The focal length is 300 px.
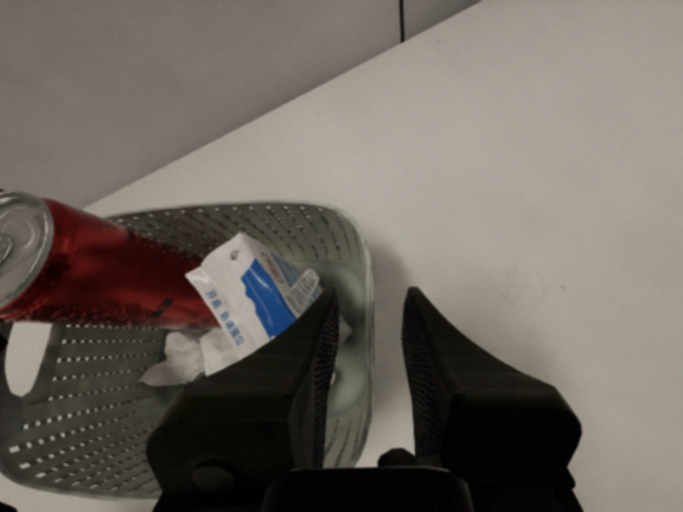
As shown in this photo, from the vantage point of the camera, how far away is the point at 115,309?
0.559 ft

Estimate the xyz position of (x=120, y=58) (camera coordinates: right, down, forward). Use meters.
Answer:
(-0.161, -0.149, 0.249)

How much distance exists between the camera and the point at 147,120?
297mm

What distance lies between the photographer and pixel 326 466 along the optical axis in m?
0.155

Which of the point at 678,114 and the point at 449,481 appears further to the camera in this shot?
the point at 678,114

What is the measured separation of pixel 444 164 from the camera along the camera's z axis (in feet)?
0.855

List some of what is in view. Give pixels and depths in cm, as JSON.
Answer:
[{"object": "red soda can", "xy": [27, 268], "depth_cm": 14.0}]

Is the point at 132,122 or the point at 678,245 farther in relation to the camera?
the point at 132,122

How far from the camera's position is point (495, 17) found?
0.951 ft

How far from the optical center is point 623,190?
0.213 meters

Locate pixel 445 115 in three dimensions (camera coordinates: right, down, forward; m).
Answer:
(0.104, -0.136, 0.274)

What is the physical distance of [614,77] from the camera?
239 mm

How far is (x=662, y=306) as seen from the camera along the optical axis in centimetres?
18.5

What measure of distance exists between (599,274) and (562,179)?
0.085 metres

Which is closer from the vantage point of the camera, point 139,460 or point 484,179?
point 139,460

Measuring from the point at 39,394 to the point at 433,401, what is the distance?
0.252 metres

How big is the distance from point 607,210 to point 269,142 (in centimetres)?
31.6

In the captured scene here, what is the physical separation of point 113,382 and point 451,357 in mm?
270
